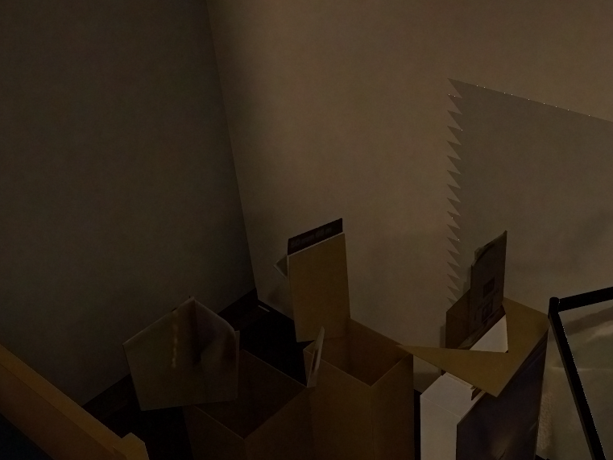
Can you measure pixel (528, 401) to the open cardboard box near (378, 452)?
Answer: 0.51 m
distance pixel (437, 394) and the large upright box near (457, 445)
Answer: 0.14 m
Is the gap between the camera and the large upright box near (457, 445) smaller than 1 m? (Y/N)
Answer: N
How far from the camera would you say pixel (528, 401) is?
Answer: 2.41 m
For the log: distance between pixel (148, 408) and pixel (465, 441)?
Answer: 0.93 m
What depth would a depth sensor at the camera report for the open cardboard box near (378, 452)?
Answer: 2.60 m
